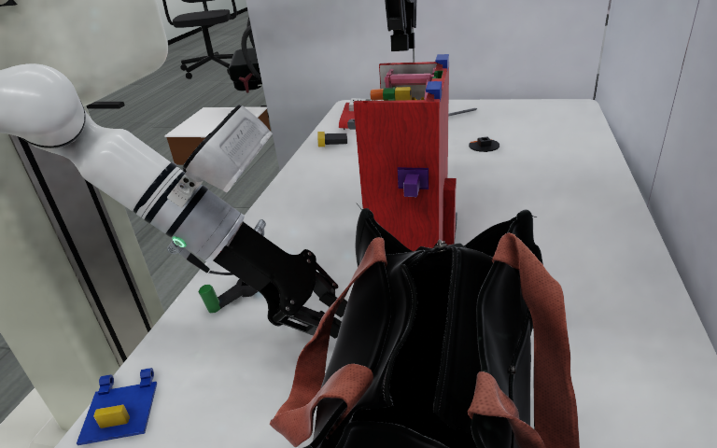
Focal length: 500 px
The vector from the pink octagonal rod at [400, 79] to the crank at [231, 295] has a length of 33 centimeters.
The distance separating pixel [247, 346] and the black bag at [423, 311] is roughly 21 centimeters.
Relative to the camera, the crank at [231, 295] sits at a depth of 60 centimeters.
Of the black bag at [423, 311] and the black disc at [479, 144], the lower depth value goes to the black bag.
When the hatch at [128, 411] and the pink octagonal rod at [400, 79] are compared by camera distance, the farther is the pink octagonal rod.
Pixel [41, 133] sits 40 centimeters from the camera.
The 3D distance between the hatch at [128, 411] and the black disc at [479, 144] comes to 71 centimeters.
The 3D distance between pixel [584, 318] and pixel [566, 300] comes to 3 centimeters.
